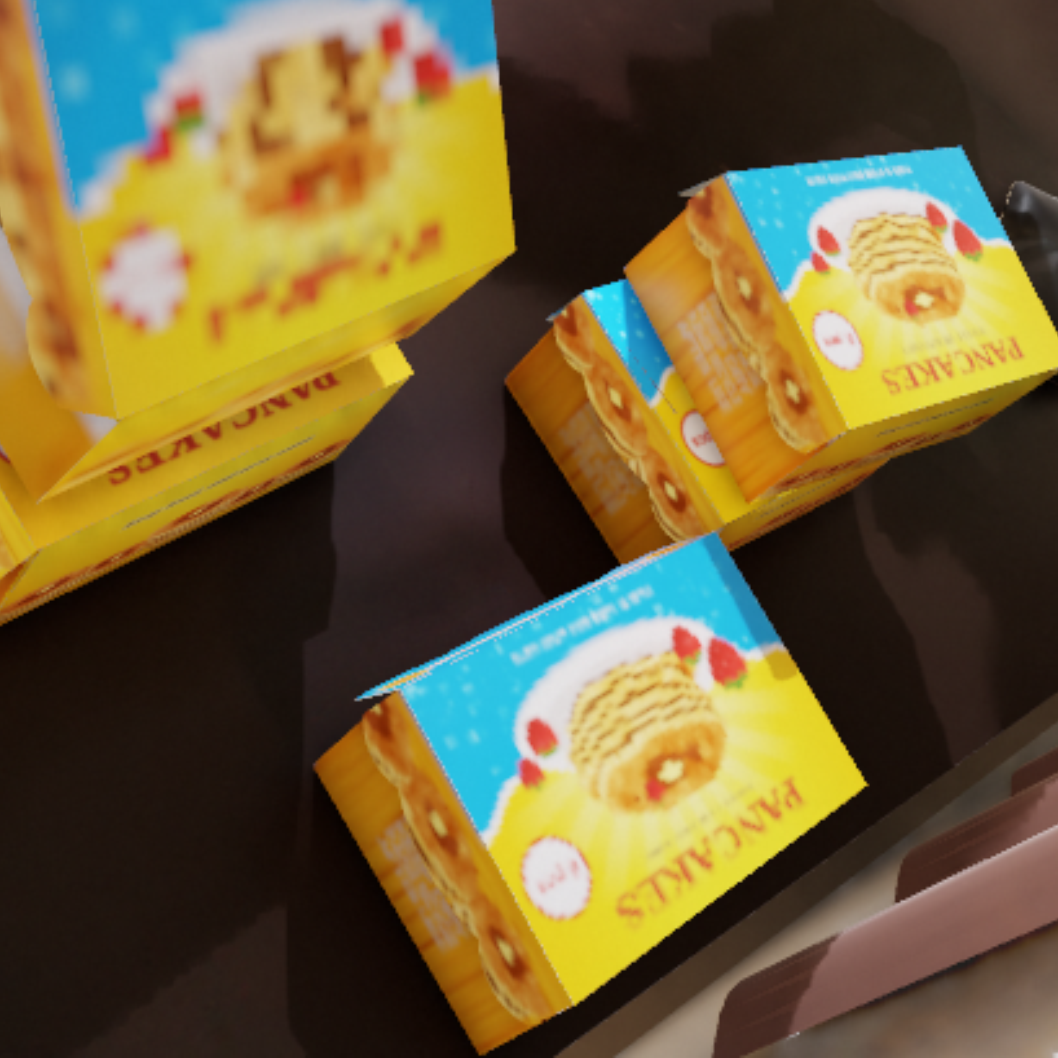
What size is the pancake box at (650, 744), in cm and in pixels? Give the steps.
Physical span ≈ 17.5 cm
Edge pixels: (388, 895), (793, 662)
Span in pixels = √((793 − 388)² + (895 − 662)²) = 467 px
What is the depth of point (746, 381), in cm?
66.2
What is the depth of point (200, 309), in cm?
45.8
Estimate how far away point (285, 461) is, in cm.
60.7
